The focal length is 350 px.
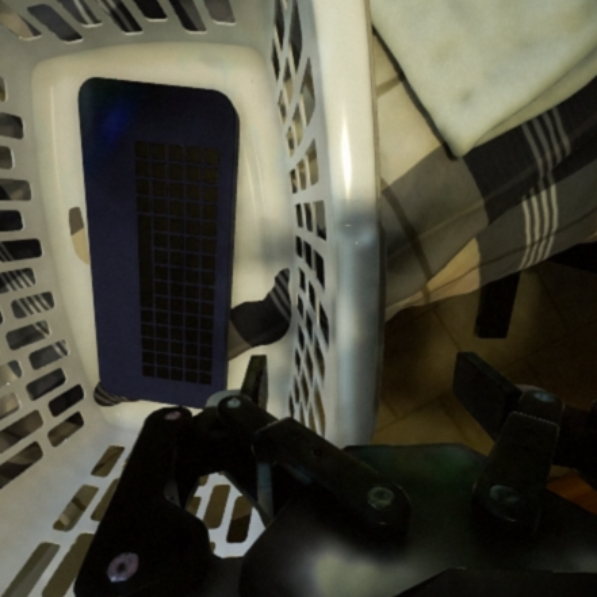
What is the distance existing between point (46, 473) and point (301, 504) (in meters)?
0.474

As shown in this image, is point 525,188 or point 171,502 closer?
point 171,502

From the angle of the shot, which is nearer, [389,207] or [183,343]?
[389,207]

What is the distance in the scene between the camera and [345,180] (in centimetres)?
16.1

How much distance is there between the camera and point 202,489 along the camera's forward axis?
41.4 cm

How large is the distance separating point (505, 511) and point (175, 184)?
0.402 metres

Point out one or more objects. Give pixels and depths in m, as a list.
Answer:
- keyboard (165, 180): 0.389 m

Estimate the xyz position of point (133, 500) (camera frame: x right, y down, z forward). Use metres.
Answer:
(-0.037, 0.045, 0.076)

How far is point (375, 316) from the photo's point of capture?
17.5 cm

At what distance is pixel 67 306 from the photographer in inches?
17.85

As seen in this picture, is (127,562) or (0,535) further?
(0,535)

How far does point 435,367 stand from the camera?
1.182 metres

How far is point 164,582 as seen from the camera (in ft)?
0.197

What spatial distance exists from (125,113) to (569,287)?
1237 millimetres

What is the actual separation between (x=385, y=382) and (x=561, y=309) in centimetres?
58.5

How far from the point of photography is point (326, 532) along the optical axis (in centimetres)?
7.0

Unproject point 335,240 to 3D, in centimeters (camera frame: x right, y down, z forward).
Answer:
(1.7, -2.7, 16.8)

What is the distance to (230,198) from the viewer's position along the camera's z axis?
389 mm
